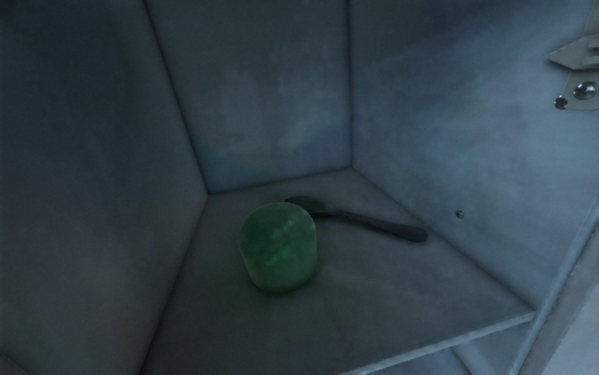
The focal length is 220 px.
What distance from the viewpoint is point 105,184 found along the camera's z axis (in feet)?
0.440

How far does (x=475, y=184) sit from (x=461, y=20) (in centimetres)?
10.8

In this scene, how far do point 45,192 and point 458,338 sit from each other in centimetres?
22.1

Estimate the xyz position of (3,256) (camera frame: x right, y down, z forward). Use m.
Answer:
(-0.104, 0.024, 0.079)

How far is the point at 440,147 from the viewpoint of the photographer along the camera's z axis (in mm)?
184

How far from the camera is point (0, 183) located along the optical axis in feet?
0.270

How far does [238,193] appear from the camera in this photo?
1.110ft

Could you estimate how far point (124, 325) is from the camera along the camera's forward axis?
127 mm

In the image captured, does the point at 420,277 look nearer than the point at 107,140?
No

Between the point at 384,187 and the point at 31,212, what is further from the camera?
the point at 384,187

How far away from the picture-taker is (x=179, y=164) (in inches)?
10.06

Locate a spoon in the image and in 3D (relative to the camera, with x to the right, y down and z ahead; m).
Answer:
[314, 207], at (0.018, 0.023, 0.268)

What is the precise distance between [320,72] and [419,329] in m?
0.303

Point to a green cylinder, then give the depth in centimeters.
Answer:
(281, 246), 15.2 centimeters

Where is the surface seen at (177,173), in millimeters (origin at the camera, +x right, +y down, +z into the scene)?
(-133, -16, 246)

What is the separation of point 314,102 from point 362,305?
0.266 m

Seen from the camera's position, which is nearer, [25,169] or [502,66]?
[25,169]

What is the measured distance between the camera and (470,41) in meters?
0.142

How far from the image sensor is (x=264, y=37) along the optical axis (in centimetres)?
28.1
